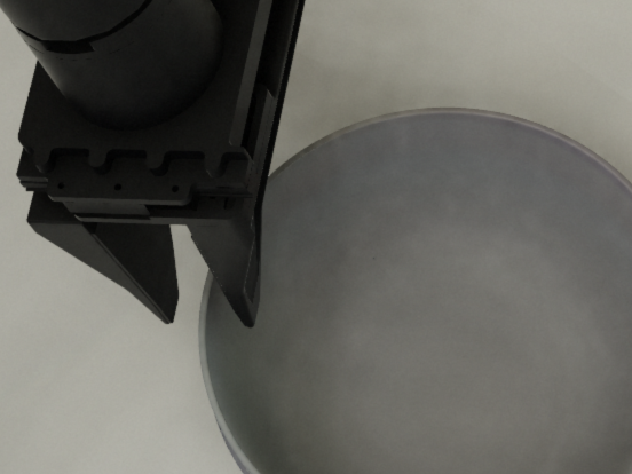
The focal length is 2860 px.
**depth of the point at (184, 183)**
roughly 91.6 centimeters

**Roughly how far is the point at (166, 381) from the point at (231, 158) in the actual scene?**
roughly 17.8 centimeters

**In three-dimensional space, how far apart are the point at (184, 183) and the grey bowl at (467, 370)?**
roughly 17.3 centimeters

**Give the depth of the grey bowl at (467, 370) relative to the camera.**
roughly 104.3 centimeters

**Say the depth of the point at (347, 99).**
roughly 111.6 centimeters

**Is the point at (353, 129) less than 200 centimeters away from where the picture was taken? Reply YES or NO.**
YES

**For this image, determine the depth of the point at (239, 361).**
roughly 102.3 centimeters

